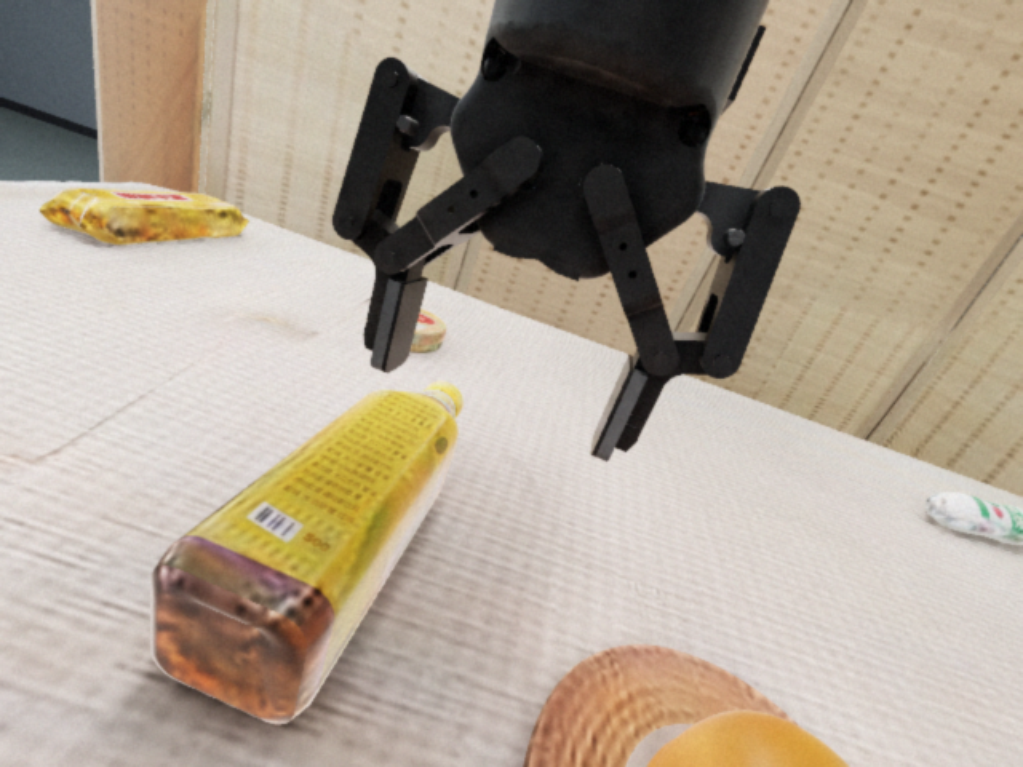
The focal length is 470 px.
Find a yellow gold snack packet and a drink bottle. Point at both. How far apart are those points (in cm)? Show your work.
Yellow gold snack packet: pixel (85, 208), depth ~ 44.1 cm
Drink bottle: pixel (248, 608), depth ~ 13.6 cm
Difference across the image ~ 39.8 cm
Depth difference = 44.1 - 13.6 = 30.5 cm
Distance = sqrt(difference across the image**2 + depth difference**2) = sqrt(39.8**2 + 30.5**2) = 50.1 cm
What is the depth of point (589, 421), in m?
0.449
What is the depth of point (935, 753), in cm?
23.4
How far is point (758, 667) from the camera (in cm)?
24.7
